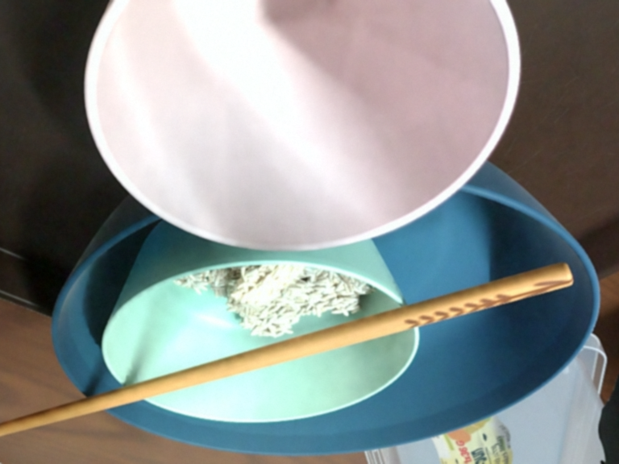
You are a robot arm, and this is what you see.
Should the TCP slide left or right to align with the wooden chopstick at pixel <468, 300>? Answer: right
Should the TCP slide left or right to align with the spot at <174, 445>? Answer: left
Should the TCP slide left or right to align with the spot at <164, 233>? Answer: left
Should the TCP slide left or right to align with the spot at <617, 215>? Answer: right
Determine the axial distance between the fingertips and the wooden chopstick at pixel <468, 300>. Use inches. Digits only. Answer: 3.9
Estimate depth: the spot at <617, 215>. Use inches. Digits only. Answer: 10.5
